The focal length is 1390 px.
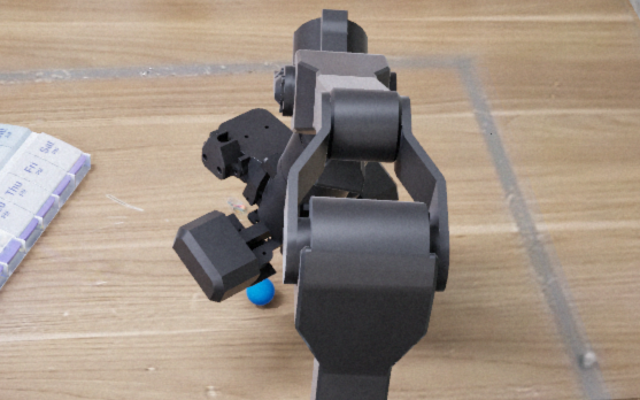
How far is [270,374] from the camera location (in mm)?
1141

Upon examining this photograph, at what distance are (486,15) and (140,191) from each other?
48.8cm

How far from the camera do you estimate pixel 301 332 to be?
714 millimetres

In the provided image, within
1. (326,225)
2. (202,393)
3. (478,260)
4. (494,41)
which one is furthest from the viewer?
(494,41)

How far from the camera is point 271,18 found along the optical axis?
1.524 metres

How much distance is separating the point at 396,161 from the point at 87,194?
580 mm

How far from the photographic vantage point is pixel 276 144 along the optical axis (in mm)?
1067

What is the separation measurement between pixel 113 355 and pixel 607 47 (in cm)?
69.4

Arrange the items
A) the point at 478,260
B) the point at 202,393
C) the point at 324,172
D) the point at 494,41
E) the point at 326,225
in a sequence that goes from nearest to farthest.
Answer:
the point at 326,225, the point at 324,172, the point at 202,393, the point at 478,260, the point at 494,41

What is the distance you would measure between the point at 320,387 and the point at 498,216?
0.601 m

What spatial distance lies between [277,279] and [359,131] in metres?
0.490

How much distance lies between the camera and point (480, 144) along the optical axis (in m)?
1.391

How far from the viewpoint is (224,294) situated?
1034mm

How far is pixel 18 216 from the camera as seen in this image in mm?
1223

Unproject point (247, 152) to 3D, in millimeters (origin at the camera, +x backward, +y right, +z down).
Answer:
(-1057, -55, -36)

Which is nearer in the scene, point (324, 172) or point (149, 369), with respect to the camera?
point (324, 172)

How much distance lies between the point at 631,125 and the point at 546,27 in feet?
0.602

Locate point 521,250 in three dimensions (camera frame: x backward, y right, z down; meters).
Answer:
(-1.279, 0.185, 0.046)

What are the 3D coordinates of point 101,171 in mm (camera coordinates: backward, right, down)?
(-1311, -206, -27)

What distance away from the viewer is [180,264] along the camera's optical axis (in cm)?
122.7

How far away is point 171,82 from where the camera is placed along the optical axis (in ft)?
4.672

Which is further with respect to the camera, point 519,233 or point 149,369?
point 519,233

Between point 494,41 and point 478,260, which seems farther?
point 494,41
